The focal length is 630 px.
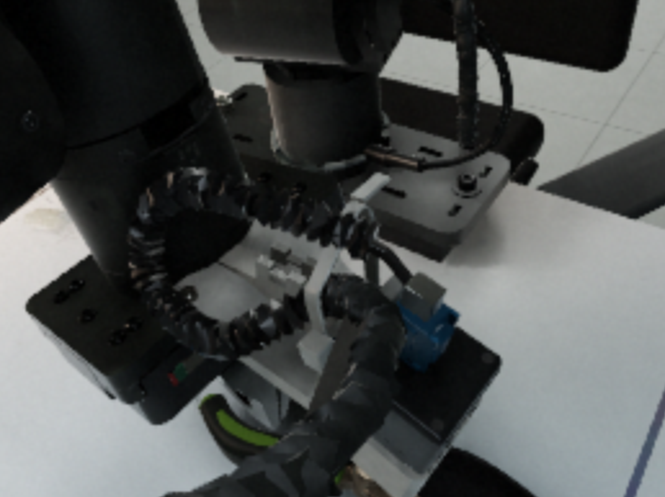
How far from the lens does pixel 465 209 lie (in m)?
0.324

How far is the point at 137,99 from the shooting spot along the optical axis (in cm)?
16.1

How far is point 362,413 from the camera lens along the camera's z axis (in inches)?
3.58

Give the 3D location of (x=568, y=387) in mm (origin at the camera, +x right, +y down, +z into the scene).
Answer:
(100, 58, 279)

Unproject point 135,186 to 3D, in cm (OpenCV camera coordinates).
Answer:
(-5.5, -1.8, 17.2)

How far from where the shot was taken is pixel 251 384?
0.733 feet

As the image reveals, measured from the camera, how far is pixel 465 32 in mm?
264

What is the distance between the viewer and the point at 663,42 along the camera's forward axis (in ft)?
6.032

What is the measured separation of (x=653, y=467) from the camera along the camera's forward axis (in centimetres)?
25.2

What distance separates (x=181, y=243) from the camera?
0.187 meters

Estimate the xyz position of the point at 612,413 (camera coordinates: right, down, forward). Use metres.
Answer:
(0.113, 0.066, 0.269)

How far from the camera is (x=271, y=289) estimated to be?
18.0 centimetres
